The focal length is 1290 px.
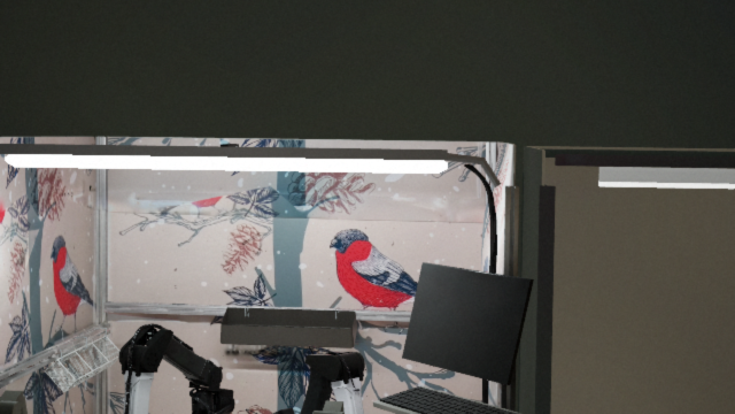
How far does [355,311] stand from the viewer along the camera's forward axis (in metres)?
3.926

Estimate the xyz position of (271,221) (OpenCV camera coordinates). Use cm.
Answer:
(-29.7, 4.5, 399.5)

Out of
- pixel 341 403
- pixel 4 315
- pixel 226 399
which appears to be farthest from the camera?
pixel 226 399

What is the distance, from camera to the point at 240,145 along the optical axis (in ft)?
13.075

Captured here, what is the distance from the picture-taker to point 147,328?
10.893 feet

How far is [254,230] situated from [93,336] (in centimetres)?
58.2

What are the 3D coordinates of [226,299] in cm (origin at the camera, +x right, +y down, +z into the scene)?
(-43.9, 28.8, 402.0)

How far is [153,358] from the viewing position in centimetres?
324.7

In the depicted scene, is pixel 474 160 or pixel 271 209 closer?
pixel 474 160

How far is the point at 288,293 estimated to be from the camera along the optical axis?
4004mm

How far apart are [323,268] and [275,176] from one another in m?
0.321

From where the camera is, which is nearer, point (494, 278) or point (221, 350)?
point (494, 278)

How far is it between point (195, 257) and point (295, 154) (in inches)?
48.13

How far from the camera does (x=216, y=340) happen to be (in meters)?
4.029

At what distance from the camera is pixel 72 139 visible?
3841mm

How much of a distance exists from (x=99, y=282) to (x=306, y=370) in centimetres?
69.9

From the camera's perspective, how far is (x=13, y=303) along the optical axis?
131.78 inches
